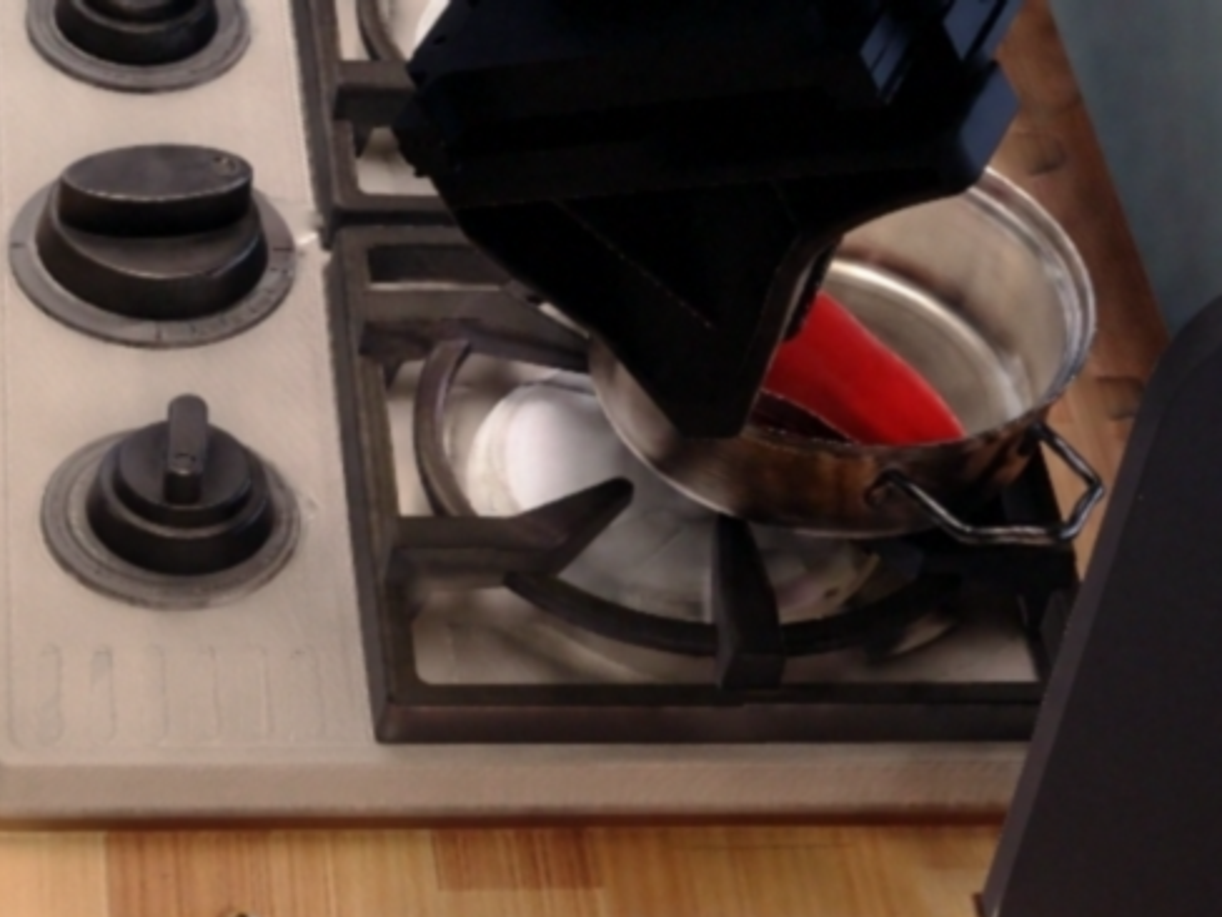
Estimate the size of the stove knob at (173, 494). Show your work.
True size ≈ 3.2 cm
Edge pixels: (122, 440), (239, 563)
Apparent size = √((239 − 122)² + (563 − 440)²) = 170 px
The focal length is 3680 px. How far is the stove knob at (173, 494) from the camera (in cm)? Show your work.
Distance from the camera = focal length × true size / apparent size = 3680 × 3.2 / 170 = 69.3 cm
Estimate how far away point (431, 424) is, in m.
0.71
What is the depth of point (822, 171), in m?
0.56
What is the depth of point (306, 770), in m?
0.66
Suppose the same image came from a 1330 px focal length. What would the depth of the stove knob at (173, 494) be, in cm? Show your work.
Distance from the camera = focal length × true size / apparent size = 1330 × 3.2 / 170 = 25.0 cm
